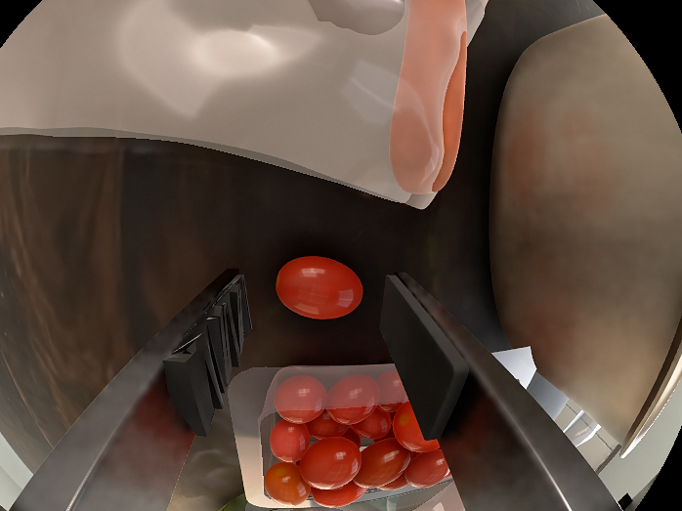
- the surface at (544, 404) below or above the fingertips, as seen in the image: Below.
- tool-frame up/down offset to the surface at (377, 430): Down: 7.5 centimeters.
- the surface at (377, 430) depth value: 11.7 centimeters.
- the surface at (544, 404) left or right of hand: Right.
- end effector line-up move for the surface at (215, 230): Left: 3.9 centimeters, up: 2.0 centimeters.
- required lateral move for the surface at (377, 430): Right.
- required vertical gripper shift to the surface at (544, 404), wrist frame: Down: 15.3 centimeters.
